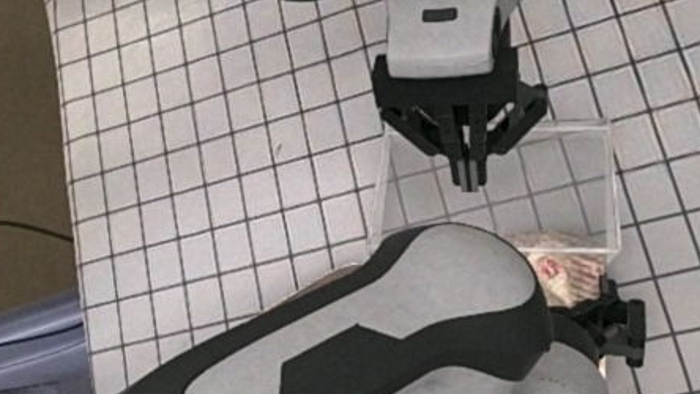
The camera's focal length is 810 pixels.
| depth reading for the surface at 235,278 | 31.2 inches |
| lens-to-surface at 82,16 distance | 36.2 inches |
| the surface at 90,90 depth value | 35.1 inches |
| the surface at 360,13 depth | 32.7 inches |
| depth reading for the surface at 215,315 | 31.0 inches |
